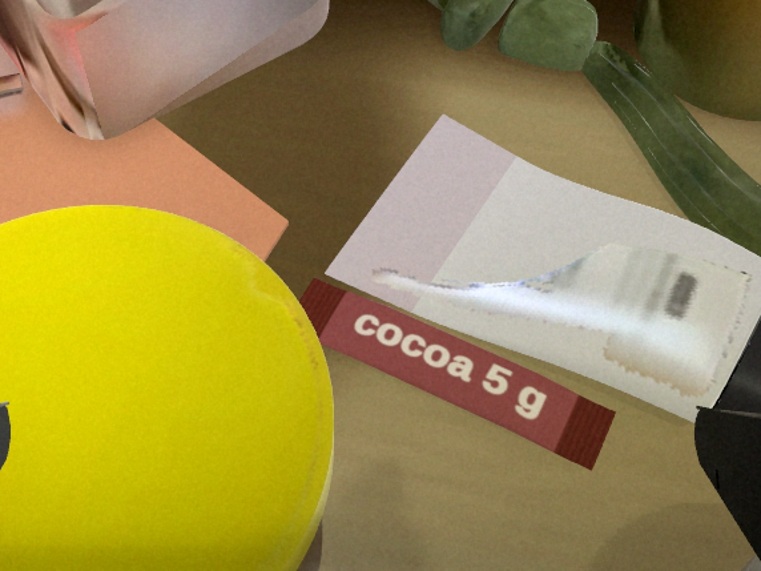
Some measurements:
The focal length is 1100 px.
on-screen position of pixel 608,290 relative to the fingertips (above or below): Above.
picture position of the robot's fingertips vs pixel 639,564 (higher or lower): Higher.
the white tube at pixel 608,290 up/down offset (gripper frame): Up by 0.1 cm.
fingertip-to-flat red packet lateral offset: Right by 3.8 cm.
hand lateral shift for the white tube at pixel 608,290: Right by 6.8 cm.
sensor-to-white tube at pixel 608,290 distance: 27.6 cm.
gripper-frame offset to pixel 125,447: Left by 3.9 cm, then down by 1.6 cm, then forward by 3.3 cm.
